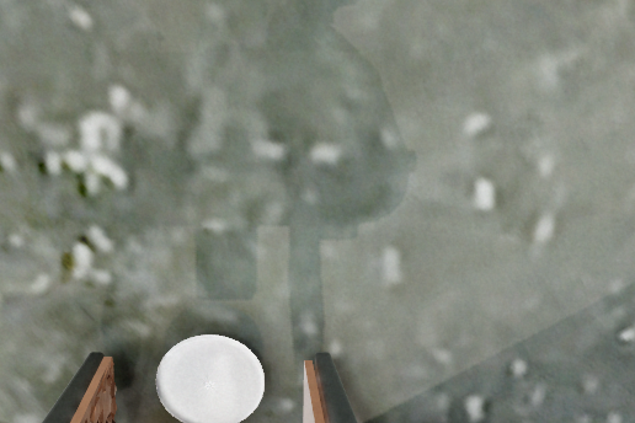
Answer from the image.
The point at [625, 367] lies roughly 11.0 cm from the fingertips.
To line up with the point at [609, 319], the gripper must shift right.
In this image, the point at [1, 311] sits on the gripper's left.
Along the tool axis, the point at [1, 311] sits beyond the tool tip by 0.6 cm.
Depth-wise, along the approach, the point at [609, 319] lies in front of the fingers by 0.7 cm.
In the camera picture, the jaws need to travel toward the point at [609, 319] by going up.
